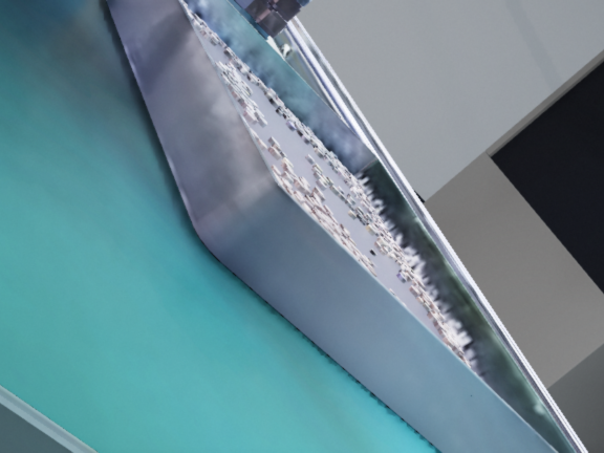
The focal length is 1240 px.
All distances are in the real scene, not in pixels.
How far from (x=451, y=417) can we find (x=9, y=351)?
212 millimetres

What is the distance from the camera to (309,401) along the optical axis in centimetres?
30.1

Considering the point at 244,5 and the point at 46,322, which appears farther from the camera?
the point at 244,5

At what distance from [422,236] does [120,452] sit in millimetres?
387

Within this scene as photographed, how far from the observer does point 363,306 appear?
344 mm

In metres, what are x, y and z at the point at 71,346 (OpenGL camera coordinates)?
(-0.038, -0.020, -0.206)

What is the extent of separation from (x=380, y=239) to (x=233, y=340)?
257mm

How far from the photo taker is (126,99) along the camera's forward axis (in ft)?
1.218

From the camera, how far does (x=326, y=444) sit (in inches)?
11.30

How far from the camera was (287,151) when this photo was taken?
0.508 metres

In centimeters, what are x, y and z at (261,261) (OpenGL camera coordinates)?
(-1.1, -0.9, -32.6)

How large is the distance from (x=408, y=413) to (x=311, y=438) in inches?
3.59

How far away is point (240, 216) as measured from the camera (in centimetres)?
32.1

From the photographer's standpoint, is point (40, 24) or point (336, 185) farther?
point (336, 185)

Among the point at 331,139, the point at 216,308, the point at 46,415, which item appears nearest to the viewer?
the point at 46,415

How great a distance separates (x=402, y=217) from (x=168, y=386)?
36.5 cm

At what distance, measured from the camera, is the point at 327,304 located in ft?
1.114

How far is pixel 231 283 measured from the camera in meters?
0.319

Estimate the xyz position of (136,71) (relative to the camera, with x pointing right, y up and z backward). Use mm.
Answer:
(-53, 50, -402)

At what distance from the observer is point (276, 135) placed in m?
0.513

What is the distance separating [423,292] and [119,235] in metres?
0.280

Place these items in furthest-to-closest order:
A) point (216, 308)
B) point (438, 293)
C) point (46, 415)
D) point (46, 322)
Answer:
point (438, 293)
point (216, 308)
point (46, 322)
point (46, 415)

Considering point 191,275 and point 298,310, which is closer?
point 191,275
